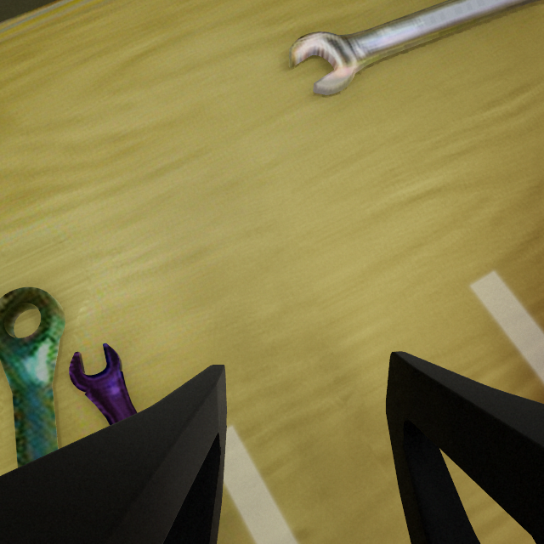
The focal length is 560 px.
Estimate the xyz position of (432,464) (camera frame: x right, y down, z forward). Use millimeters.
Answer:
(28, 34, 97)

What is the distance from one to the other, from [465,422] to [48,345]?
0.519 ft

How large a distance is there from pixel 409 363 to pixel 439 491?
0.071 ft

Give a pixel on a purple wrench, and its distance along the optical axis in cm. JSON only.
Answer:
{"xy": [111, 390], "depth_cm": 19.0}

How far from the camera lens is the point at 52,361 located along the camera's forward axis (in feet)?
0.630

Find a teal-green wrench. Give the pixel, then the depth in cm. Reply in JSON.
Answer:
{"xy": [19, 365], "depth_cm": 19.0}

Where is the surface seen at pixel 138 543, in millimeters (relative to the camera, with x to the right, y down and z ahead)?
(-12, 25, 51)

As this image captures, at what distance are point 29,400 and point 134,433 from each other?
0.138 meters

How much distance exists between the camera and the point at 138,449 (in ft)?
0.202

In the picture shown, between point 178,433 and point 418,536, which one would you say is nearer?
point 178,433

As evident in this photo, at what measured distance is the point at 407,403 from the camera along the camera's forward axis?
3.83 inches

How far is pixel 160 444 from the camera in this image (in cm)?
6.3

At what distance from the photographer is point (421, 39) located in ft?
0.793

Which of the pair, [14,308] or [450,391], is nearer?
[450,391]

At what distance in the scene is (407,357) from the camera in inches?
4.06

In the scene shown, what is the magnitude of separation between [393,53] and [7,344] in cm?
19.3

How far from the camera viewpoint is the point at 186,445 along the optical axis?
7.1cm

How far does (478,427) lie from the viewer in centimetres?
6.8

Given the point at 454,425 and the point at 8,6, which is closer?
the point at 454,425

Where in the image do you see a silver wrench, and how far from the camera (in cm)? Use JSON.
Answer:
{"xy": [433, 18], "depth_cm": 24.5}
